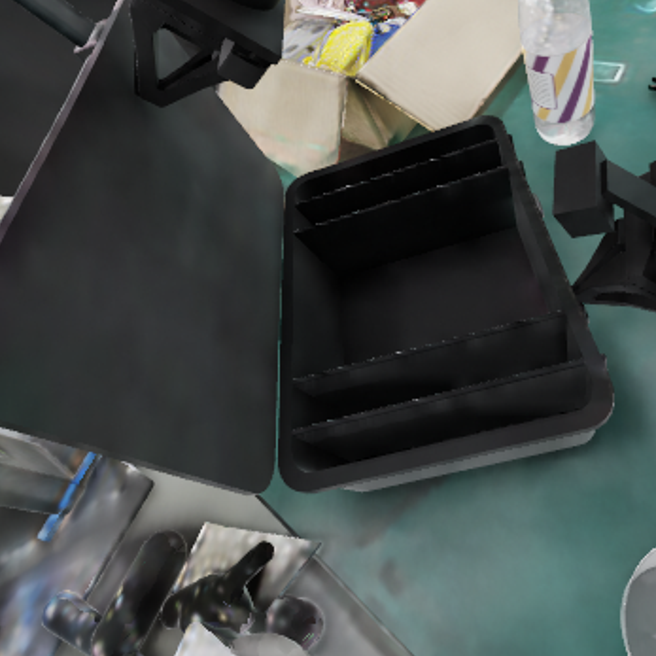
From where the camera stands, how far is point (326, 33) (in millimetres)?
600

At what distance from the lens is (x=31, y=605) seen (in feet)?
1.76

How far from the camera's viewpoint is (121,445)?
0.25 m

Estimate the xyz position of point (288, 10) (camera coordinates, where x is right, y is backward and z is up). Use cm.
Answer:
(-6.0, -63.5, 47.3)

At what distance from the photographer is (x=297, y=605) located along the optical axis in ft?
1.35

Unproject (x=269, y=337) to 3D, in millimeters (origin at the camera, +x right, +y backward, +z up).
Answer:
(-38, -393, 6)

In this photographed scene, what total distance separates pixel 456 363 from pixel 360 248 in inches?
5.99

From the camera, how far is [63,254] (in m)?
0.23

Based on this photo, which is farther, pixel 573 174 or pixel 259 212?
pixel 259 212

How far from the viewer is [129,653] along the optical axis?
461 mm

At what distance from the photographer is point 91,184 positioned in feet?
0.82

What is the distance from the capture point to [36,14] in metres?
0.26

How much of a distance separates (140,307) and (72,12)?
0.604ft

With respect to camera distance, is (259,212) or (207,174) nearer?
(207,174)

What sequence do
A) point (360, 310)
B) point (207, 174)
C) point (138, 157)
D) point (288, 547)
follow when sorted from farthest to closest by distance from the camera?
point (360, 310)
point (288, 547)
point (207, 174)
point (138, 157)

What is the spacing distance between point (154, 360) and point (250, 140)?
0.758 ft

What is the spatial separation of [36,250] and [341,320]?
0.30 metres
